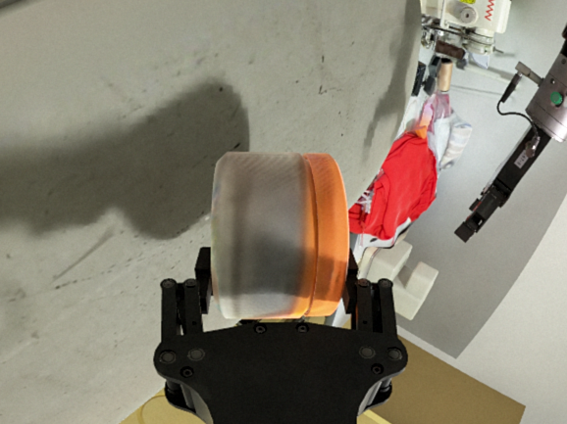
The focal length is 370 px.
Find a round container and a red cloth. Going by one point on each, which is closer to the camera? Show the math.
Round container: pixel (247, 260), depth: about 15.2 cm
Red cloth: pixel (395, 199), depth: about 92.6 cm
Depths: 15.2 < 92.6
Answer: round container
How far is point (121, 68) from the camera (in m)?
0.168
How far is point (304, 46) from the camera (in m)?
0.271
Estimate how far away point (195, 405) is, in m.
0.108
